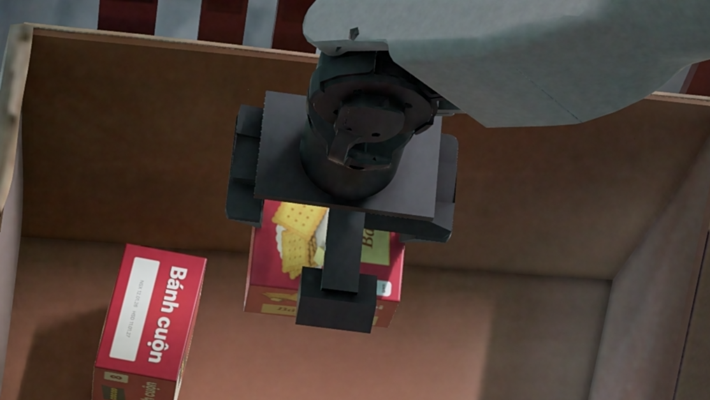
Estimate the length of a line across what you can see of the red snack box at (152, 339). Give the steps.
True size ~ 6.3 cm
Edge pixels: (102, 328), (189, 347)
Size in the image = sqrt((189 - 102)**2 + (347 - 328)**2) = 89 px
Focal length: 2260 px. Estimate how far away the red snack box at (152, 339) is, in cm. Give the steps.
Distance = focal length * true size / size in the image = 2260 * 6.3 / 89 = 160.0 cm
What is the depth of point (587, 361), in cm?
176.7
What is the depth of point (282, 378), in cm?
172.3
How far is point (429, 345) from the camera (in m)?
1.752
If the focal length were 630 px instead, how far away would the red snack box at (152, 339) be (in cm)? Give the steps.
Distance = focal length * true size / size in the image = 630 * 6.3 / 89 = 44.6 cm
